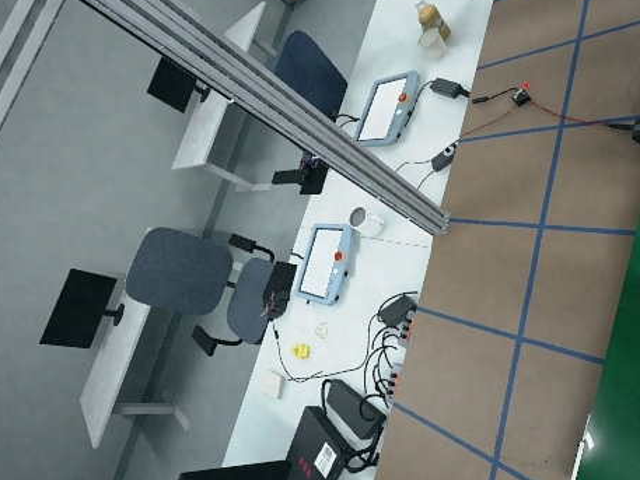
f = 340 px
Is the pendant @ (322, 266) further away from the camera than the computer @ (312, 449)? Write 1 for yes and 0 for no.

1

Is distance camera to the drink bottle @ (429, 11) smaller than 80 centimetres? Write 1 for yes and 0 for no.

0

Is the power brick @ (345, 395) more remote from the camera than the spot at pixel (378, 136)? Write 1 for yes and 0 for no.

0

Next: depth of the spot at pixel (360, 70) minus depth of the spot at pixel (528, 122). Spell it out.

sixty-eight centimetres

At what distance from the camera does the spot at pixel (607, 410) appear? Spell it out.

fifty-six centimetres

Which would the camera see as farther away: the spot at pixel (581, 182) or the spot at pixel (637, 248)?

the spot at pixel (581, 182)

Compute the depth of the spot at pixel (559, 62) in camera coordinates. Spell it out.

eighty-four centimetres

How far are the computer @ (312, 449) and the power brick @ (345, 395) from each other? Spell it out.

eighteen centimetres

